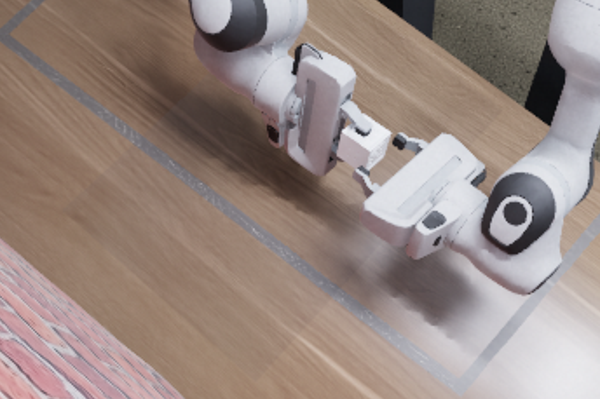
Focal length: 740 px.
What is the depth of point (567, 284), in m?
1.214
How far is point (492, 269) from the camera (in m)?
0.988
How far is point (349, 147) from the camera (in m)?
1.037
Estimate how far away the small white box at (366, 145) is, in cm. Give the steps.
Real size ≈ 7.0 cm
Opposite edges: (343, 130), (382, 156)
Size in the image = √((382 − 343)² + (156 − 130)²) = 47 px
Distance from the camera = focal length × real size / size in the image = 740 × 7.0 / 47 = 110.2 cm
